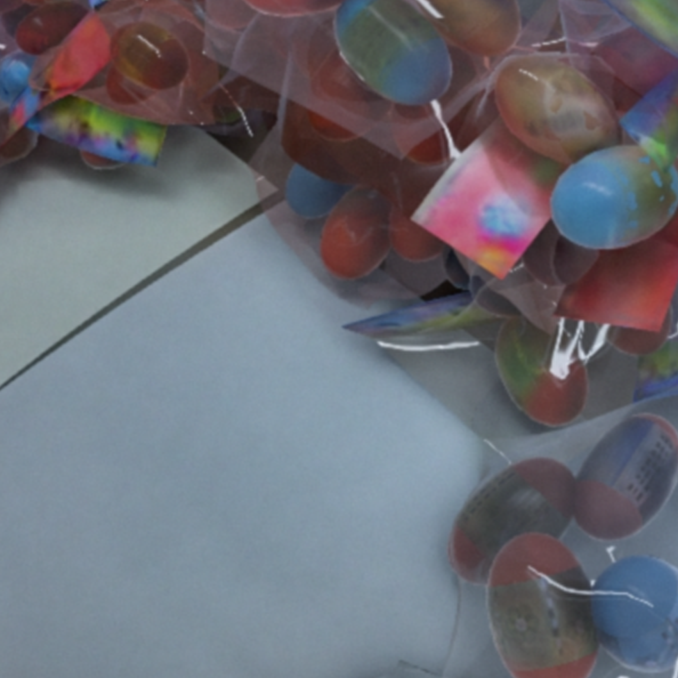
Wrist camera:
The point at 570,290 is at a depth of 18.4 cm.
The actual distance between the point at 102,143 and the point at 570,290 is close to 22.8 cm.
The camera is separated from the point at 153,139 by 28.6 cm.
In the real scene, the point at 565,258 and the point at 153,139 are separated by 19.9 cm, point to point.
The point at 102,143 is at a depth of 29.2 cm.
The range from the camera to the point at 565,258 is 17.8 cm.
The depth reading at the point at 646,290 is 17.0 cm.
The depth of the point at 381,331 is 23.3 cm.
